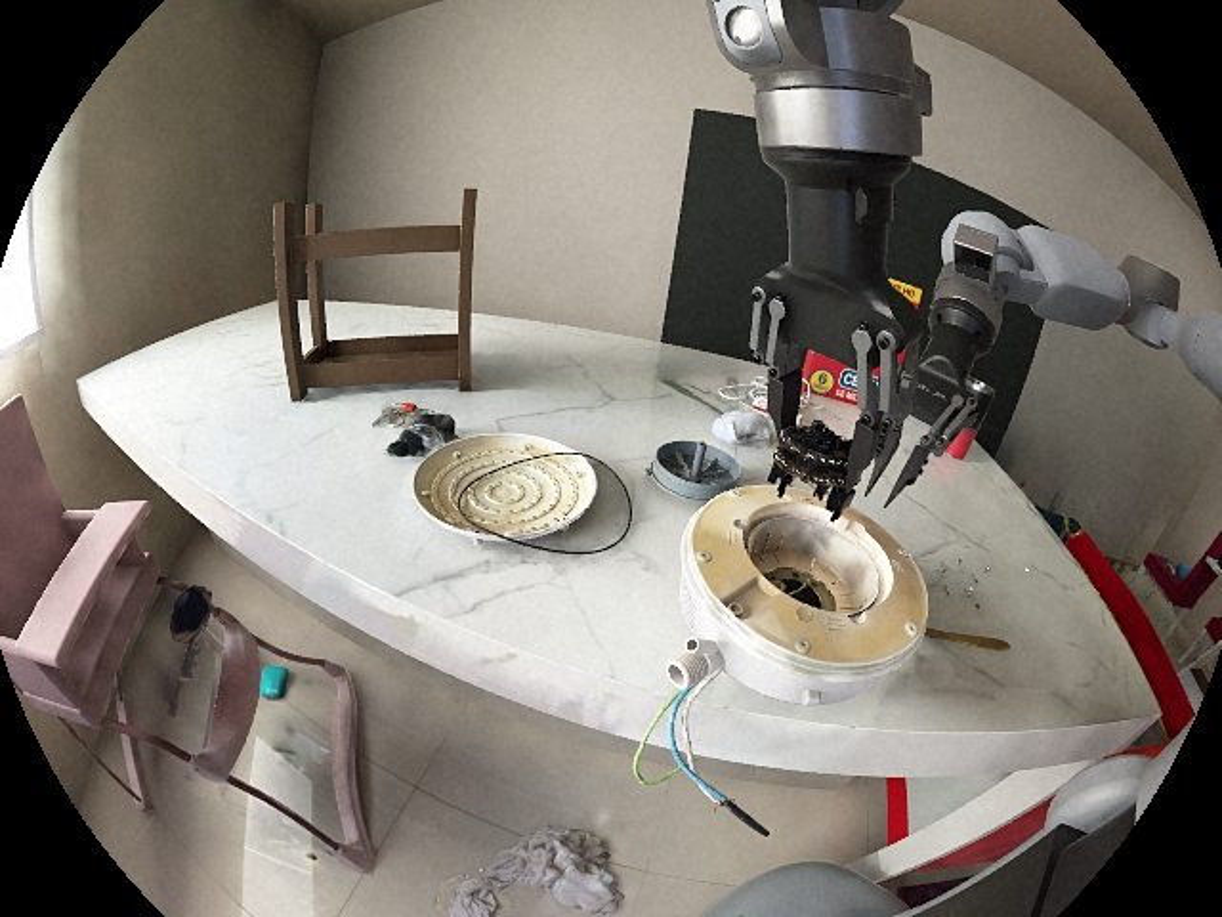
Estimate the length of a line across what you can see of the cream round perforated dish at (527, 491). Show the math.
Physical size ≈ 19.6 cm
Opposite edges: (414, 495), (597, 478)
Size in pixels = √((597 - 414)² + (495 - 478)²) = 184 px
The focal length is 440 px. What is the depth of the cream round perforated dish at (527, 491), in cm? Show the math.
Distance = focal length · physical size / size in pixels = 440 · 19.6 / 184 = 46.9 cm
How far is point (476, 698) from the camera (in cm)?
106.7
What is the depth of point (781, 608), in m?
0.232
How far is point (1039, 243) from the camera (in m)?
0.271
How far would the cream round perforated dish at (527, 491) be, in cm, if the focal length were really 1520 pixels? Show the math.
Distance = focal length · physical size / size in pixels = 1520 · 19.6 / 184 = 161.9 cm
